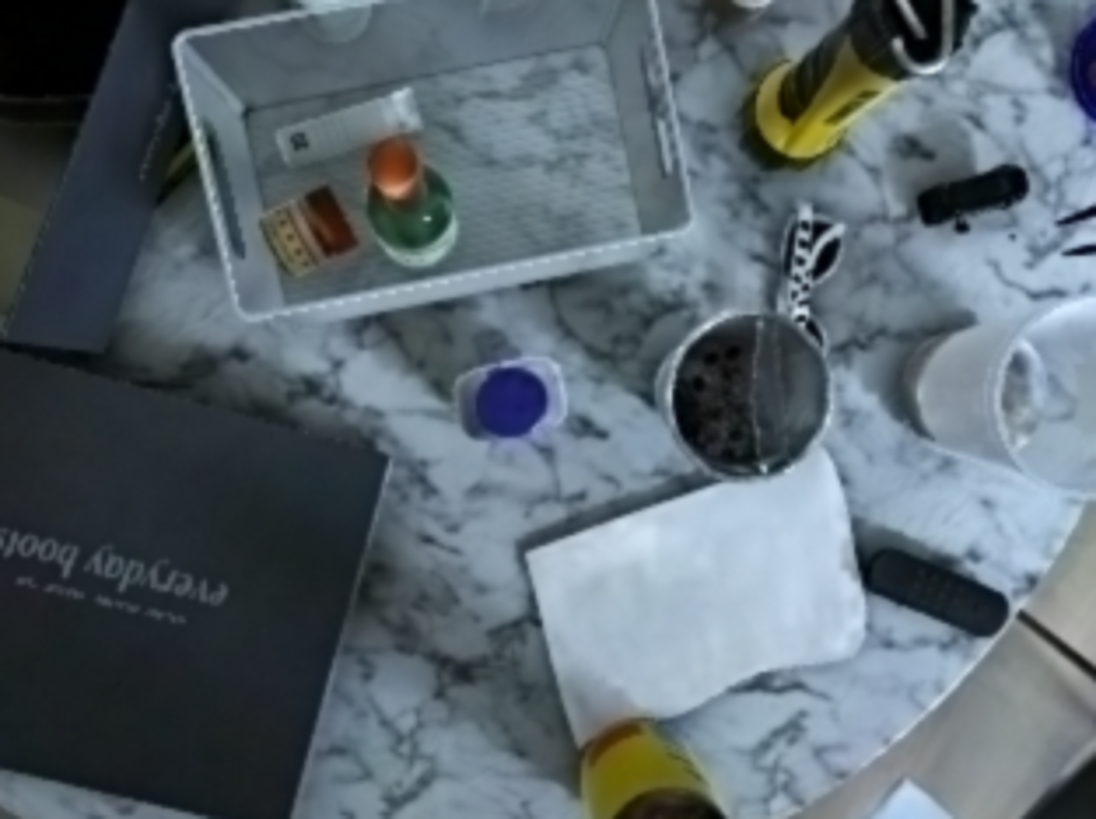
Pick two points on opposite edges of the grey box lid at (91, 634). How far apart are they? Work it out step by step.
True size ~ 26.1 cm
Edges: (55, 779), (153, 389)
Size in pixels = sqrt((153 - 55)**2 + (779 - 389)**2) = 402 px
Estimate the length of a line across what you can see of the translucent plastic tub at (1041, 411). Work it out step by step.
True size ~ 11.1 cm
Edges: (1025, 315), (1077, 496)
Size in pixels = sqrt((1077 - 1025)**2 + (496 - 315)**2) = 188 px
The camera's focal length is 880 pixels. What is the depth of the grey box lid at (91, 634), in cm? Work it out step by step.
Distance from the camera = focal length * true size / size in pixels = 880 * 26.1 / 402 = 57.1 cm
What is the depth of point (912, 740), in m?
1.425
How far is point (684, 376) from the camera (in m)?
0.528
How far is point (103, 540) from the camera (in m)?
0.559
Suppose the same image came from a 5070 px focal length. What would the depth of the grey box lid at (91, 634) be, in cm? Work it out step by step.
Distance from the camera = focal length * true size / size in pixels = 5070 * 26.1 / 402 = 329.2 cm
